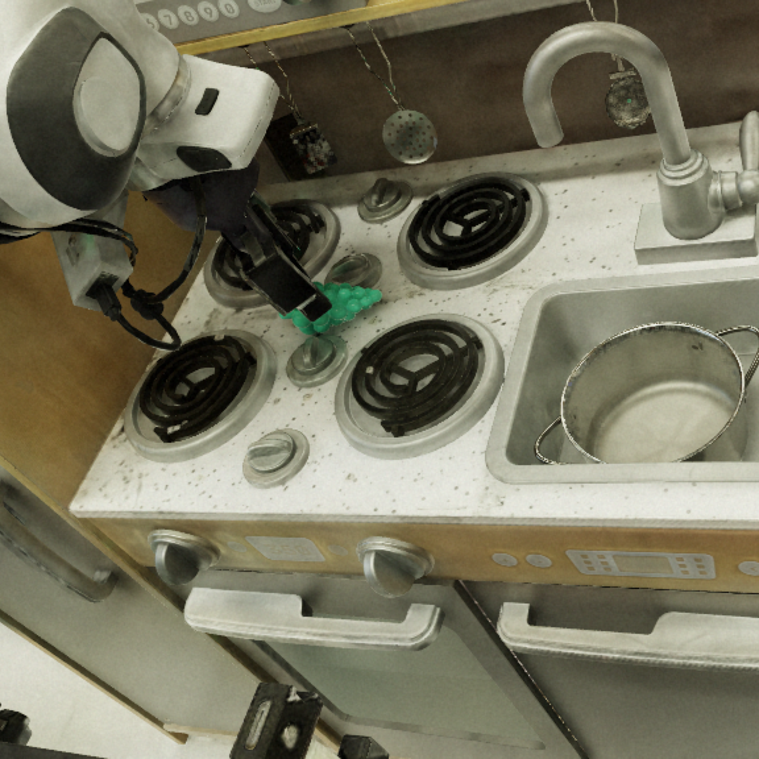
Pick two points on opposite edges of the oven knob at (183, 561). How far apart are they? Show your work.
Real span ≈ 4.2 cm
Opposite edges: (155, 561), (211, 561)
Span in the image = 211 − 155 = 56 px
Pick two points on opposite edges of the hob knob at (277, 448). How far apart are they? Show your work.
Real span ≈ 3.7 cm
Opposite edges: (250, 465), (293, 439)
Span in the image = √((293 − 250)² + (465 − 439)²) = 50 px
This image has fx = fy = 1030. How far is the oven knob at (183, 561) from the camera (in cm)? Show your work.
Distance from the camera = focal length × real span ÷ span in the image = 1030 × 4.2 ÷ 56 = 77.2 cm
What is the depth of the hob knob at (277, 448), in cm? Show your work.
Distance from the camera = focal length × real span ÷ span in the image = 1030 × 3.7 ÷ 50 = 76.2 cm
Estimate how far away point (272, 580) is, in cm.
84.9
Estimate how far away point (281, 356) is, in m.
0.856
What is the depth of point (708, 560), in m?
0.669
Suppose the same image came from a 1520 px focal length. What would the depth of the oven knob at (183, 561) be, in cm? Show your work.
Distance from the camera = focal length × real span ÷ span in the image = 1520 × 4.2 ÷ 56 = 114.0 cm
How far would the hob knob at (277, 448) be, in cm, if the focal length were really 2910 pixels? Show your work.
Distance from the camera = focal length × real span ÷ span in the image = 2910 × 3.7 ÷ 50 = 215.3 cm
